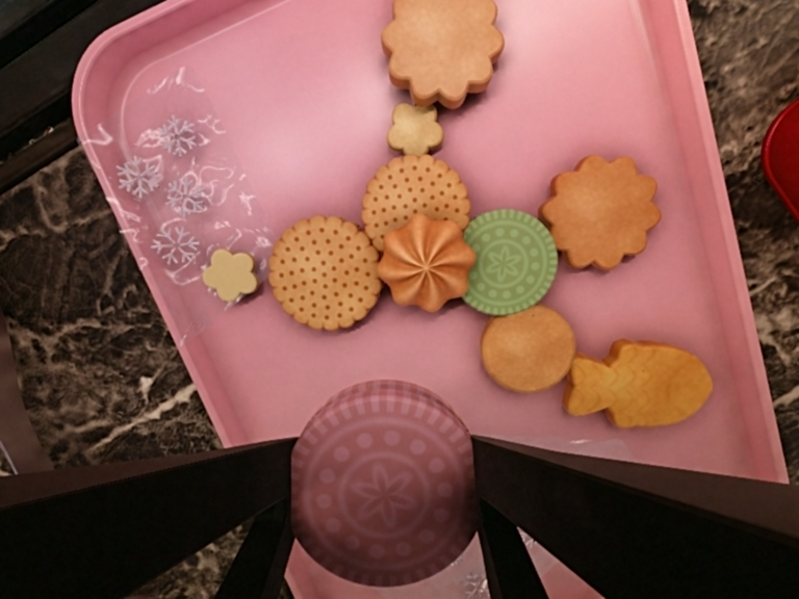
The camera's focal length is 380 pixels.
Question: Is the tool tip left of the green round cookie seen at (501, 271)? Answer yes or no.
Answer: yes

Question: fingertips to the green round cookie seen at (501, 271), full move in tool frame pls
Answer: 4.2 cm to the right, 4.4 cm up and 6.3 cm forward

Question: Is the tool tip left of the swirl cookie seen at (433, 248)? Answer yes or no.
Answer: yes

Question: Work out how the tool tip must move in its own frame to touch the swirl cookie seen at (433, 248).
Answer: 1.5 cm to the right, 5.3 cm up and 5.1 cm forward

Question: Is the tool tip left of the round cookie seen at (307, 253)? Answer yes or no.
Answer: no

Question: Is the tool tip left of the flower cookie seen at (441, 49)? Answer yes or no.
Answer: yes

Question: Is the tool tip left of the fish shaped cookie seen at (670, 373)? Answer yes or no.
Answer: yes

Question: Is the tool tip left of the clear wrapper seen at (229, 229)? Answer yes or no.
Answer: no

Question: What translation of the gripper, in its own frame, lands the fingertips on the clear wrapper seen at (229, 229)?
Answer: 6.6 cm to the left, 6.1 cm up and 7.5 cm forward

